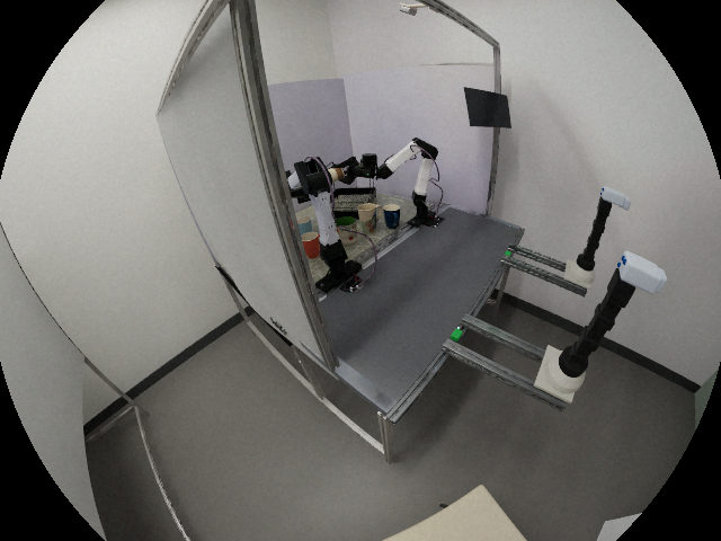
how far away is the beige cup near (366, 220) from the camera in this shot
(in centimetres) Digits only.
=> 122.1
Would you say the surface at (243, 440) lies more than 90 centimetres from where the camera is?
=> yes
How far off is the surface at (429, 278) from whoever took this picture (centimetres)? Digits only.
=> 95.3
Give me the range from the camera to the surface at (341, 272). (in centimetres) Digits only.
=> 96.7
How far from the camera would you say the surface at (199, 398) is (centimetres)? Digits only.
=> 135.5
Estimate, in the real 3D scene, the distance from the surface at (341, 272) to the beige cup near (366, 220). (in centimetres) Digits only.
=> 36.9
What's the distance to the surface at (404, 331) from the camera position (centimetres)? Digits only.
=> 76.7
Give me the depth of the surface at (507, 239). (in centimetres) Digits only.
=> 112.4
